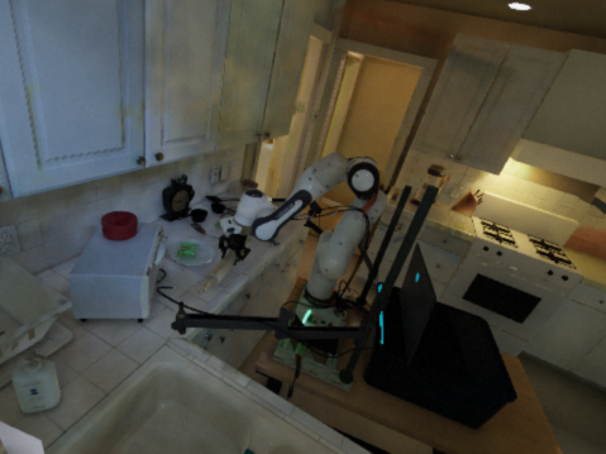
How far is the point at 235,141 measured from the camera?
1453mm

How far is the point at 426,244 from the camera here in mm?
2731

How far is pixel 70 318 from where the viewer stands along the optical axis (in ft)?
3.262

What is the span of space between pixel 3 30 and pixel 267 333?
84.08 inches

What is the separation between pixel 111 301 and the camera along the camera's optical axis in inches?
38.00

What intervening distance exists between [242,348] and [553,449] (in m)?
1.418

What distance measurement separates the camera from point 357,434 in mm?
1834

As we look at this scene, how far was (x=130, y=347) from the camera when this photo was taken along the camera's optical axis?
3.152ft

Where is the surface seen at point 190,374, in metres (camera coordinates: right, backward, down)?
(-0.352, -0.940, 0.459)

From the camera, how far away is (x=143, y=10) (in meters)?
0.808

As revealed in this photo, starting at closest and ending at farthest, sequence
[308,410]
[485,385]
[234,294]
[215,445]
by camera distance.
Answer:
[215,445] < [485,385] < [234,294] < [308,410]

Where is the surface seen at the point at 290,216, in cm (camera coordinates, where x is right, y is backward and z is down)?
(-4.8, -107.8, -3.6)

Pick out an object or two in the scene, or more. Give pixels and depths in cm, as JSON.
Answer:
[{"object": "white toaster oven", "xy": [119, 294], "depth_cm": 96.0}, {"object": "white dish rack", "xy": [9, 296], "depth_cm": 93.4}, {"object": "wooden rolling pin", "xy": [224, 266], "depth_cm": 125.3}, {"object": "drawer", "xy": [433, 238], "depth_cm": 269.1}, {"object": "cabinet door", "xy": [175, 49], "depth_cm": 94.2}]

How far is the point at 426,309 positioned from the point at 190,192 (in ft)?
4.437

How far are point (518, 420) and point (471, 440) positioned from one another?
269 millimetres

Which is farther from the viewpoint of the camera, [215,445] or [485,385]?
[485,385]

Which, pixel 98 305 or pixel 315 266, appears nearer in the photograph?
pixel 98 305

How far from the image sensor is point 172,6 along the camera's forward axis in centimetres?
87.8
